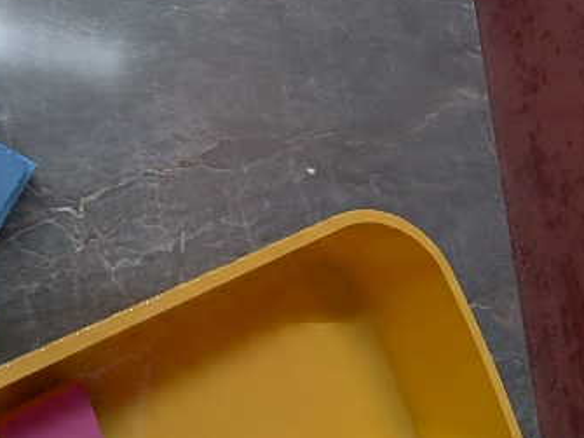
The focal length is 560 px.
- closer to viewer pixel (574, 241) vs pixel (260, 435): pixel (260, 435)
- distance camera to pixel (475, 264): 37 cm
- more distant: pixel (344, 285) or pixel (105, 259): pixel (344, 285)
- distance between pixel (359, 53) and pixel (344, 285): 15 cm
